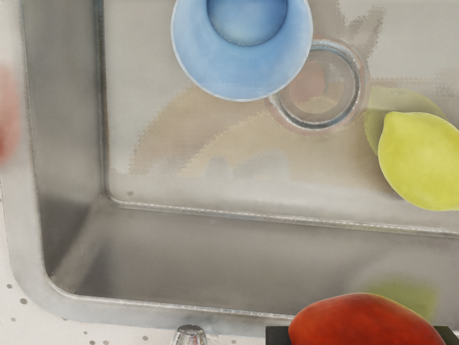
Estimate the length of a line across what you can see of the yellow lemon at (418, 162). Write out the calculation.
True span ~ 4.3 cm
Endpoints: (418, 112), (418, 207)
Apparent span = 207 - 112 = 95 px
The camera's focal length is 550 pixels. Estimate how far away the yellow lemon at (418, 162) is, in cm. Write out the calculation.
Depth = focal length * true span / apparent span = 550 * 4.3 / 95 = 24.9 cm
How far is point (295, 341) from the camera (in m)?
0.144
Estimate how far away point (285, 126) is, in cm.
27.0
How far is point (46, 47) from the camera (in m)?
0.208
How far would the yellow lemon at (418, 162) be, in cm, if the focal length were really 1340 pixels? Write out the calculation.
Depth = focal length * true span / apparent span = 1340 * 4.3 / 95 = 60.7 cm
